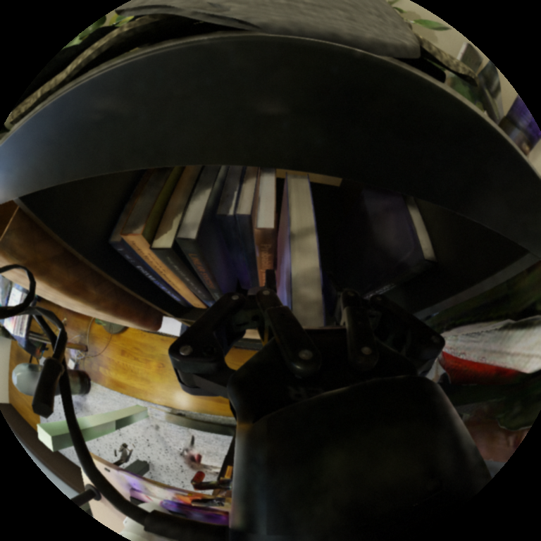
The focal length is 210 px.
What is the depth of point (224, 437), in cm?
107.9
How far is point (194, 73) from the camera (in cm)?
2.9
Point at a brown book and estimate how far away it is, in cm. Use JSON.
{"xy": [268, 181], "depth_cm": 19.3}
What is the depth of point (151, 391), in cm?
117.0
